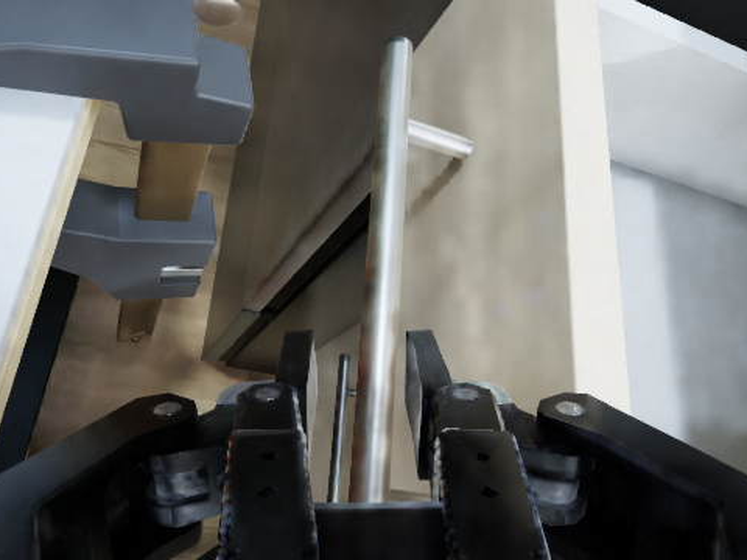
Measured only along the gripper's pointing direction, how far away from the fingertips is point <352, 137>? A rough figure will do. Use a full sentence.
The fingertips would draw level with point <352, 137> after a forward move of 13 inches.
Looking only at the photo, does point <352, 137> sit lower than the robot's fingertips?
No.
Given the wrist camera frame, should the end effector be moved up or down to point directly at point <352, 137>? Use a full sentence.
To aim directly at point <352, 137>, the end effector must shift, in its own camera frame, up.
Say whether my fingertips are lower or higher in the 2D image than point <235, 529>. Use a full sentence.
The fingertips are higher in the 2D image.
